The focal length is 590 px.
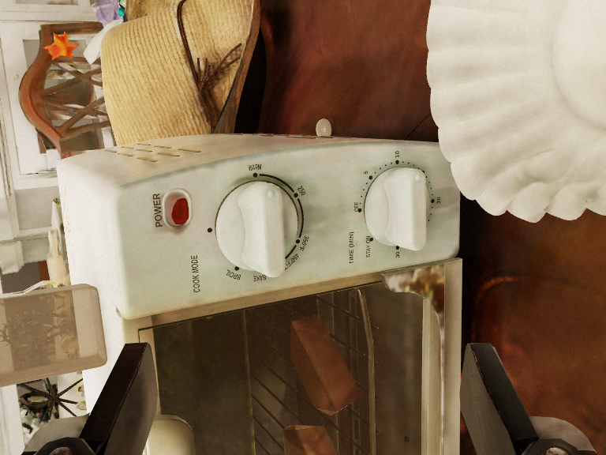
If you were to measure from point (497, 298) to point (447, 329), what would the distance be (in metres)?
0.034

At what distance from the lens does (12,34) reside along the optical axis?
176.9 centimetres

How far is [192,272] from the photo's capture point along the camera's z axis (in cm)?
25.3

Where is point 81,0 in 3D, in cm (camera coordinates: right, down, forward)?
(-70.6, -72.3, 188.4)

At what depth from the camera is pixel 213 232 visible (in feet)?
0.833

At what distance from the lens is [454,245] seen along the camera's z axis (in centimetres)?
31.7

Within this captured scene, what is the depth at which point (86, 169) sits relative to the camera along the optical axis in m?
0.326

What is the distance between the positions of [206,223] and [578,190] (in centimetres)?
14.8

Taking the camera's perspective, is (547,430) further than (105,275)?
No

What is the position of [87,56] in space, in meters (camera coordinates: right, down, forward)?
(-0.251, -0.199, 0.688)

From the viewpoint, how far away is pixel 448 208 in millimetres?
311

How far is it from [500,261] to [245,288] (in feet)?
0.482

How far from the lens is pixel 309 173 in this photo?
0.270 metres

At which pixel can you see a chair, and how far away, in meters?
(33,101), 1.685 meters

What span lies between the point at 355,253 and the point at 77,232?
177 mm

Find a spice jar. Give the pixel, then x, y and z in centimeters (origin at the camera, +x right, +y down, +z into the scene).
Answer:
(59, 334), at (-11.8, 5.2, 28.7)

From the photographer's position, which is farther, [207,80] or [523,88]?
[207,80]

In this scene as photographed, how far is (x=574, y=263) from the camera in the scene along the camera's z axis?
28.2 cm

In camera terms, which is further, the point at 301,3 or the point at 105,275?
the point at 301,3
